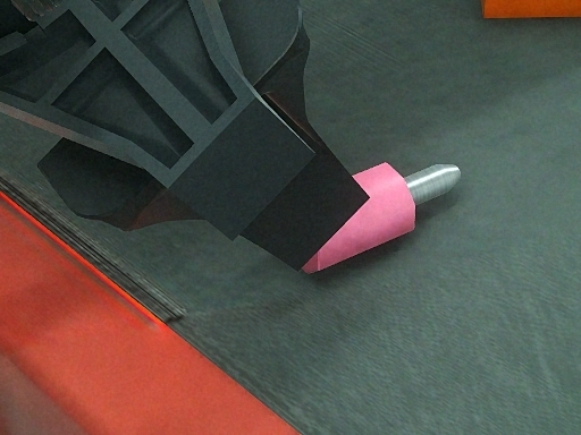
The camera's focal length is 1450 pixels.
depth of the spot at pixel column 26, row 172 relative to the spot at pixel column 70, row 163, how much more
1) 212 millimeters 2) 143 millimeters
2

Camera-to-spot at pixel column 395, row 139 range?
1) 414 millimeters 2) 236 millimeters
1

Depth-wise, how much farther is the spot at pixel column 539, row 78 than the spot at pixel column 432, row 369?
1) 40 millimeters 2) 88 millimeters
2

Checking: how far is the spot at pixel column 539, row 78 from the spot at pixel column 522, row 152?
1) 37 millimeters 2) 112 millimeters 3) 64 millimeters
1

